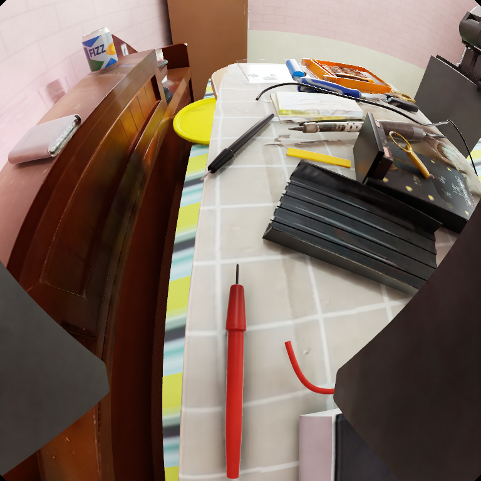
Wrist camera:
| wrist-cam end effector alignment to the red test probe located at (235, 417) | right by 0.005 m; down by 0.029 m |
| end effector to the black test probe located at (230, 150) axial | 0.093 m |
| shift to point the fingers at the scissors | right by 0.230 m; up by 0.281 m |
